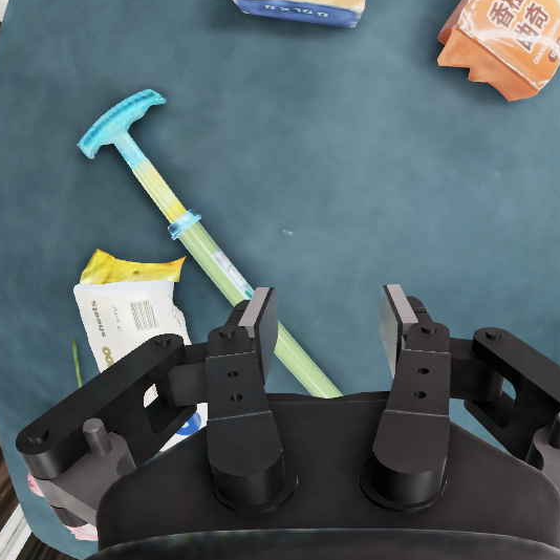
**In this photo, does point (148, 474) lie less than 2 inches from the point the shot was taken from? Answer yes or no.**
no

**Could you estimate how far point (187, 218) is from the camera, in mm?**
318 millimetres

